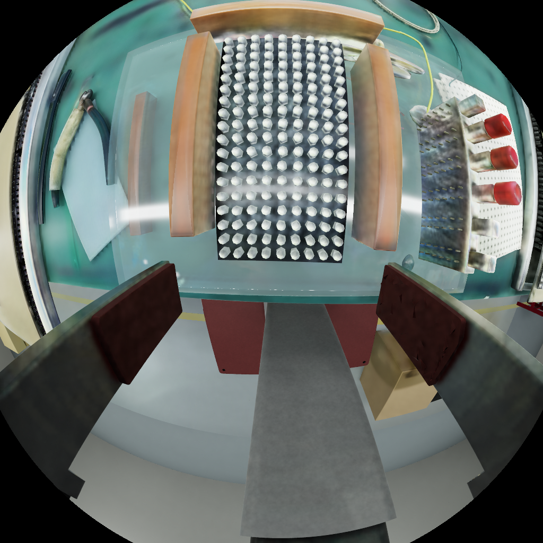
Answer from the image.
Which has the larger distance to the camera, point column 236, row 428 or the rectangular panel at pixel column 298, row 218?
point column 236, row 428
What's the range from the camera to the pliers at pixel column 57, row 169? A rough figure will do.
about 10 cm
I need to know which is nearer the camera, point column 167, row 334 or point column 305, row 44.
point column 305, row 44
